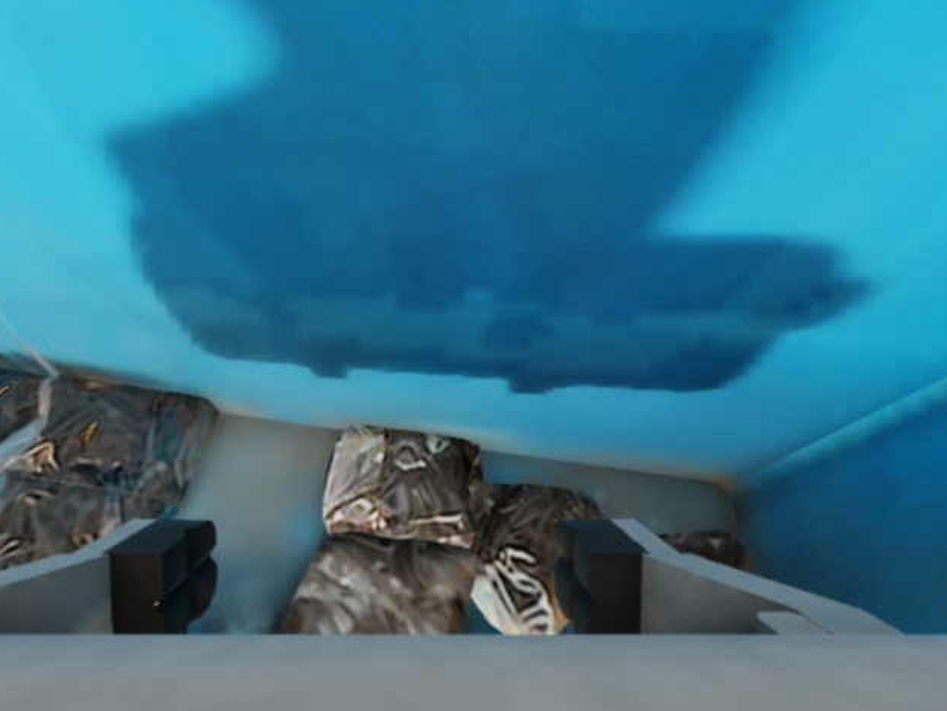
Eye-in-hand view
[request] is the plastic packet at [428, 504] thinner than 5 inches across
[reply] yep
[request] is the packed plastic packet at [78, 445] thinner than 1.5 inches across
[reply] nope
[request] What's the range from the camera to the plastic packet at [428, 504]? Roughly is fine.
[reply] 8 inches
